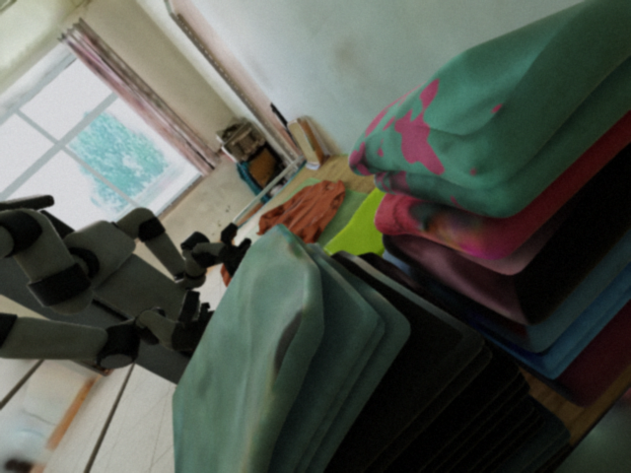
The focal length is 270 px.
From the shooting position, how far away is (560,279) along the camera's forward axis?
0.672ft

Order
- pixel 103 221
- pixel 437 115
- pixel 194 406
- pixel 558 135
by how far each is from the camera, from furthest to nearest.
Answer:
pixel 103 221
pixel 194 406
pixel 437 115
pixel 558 135

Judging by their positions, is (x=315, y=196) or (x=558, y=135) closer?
(x=558, y=135)

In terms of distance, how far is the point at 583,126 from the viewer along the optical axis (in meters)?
0.177

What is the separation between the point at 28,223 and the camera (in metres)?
0.548

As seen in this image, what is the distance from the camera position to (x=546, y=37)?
17.1 centimetres

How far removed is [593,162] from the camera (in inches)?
8.02

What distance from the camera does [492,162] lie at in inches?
6.48

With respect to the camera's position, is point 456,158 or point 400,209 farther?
point 400,209

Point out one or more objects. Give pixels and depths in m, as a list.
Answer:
- gold beige clock (301,126): 1.532 m
- pale grey-green folded garment (309,317): 0.173 m

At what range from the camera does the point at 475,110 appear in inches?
7.26

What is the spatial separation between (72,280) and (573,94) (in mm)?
853

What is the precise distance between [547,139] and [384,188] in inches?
6.92

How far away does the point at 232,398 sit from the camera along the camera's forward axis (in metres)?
0.258

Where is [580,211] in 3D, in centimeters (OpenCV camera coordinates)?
(21.0, -2.0, 21.1)

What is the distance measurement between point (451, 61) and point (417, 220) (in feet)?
0.444

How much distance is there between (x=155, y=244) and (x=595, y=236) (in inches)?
41.86

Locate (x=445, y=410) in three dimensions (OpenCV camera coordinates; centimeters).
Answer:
(10.3, 13.9, 21.2)
